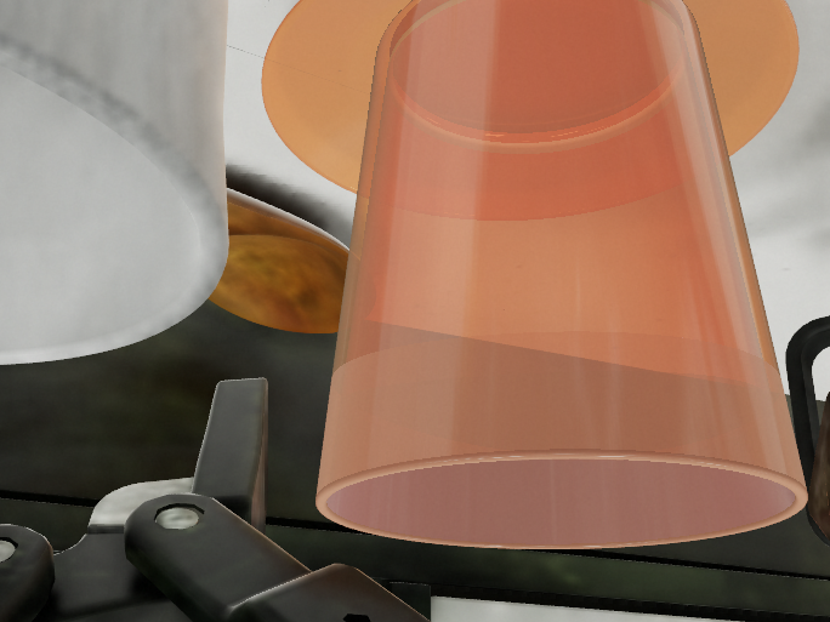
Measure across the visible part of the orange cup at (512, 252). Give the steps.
True size ≈ 6.1 cm
Endpoints: (348, 252), (752, 252)
Apparent size = 752 − 348 = 404 px
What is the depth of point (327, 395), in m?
0.32
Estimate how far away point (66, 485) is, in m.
0.28
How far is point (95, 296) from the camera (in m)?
0.12
